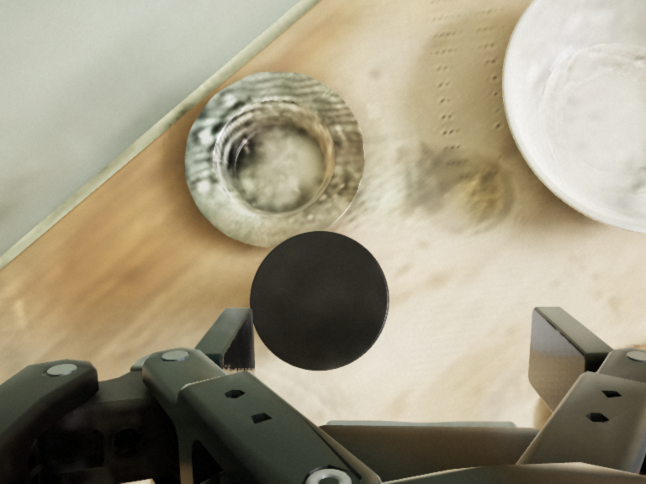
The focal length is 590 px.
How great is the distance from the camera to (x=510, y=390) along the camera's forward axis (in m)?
0.31

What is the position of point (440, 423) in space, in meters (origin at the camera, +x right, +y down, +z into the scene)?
(0.018, 0.028, 0.091)

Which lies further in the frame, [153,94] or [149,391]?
[153,94]

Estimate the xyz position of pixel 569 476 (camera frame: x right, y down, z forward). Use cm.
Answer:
(1.3, 1.3, 3.1)

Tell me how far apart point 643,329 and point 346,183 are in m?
0.18

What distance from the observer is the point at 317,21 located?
34.9cm

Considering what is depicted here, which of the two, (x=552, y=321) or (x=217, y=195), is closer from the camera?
(x=552, y=321)

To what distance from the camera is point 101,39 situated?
0.26m

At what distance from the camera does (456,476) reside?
3.2 centimetres

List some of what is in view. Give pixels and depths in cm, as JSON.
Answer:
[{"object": "round shallow container", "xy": [303, 176], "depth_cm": 33.2}]

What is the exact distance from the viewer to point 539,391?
0.15m

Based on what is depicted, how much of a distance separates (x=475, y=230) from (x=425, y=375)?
3.28 inches

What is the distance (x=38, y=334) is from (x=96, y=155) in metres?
0.10

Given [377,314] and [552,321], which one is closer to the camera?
[552,321]

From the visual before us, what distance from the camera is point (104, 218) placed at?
33.8cm

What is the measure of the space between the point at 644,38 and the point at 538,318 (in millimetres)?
246

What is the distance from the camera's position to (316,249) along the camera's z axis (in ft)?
0.71

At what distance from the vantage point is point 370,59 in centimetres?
34.3
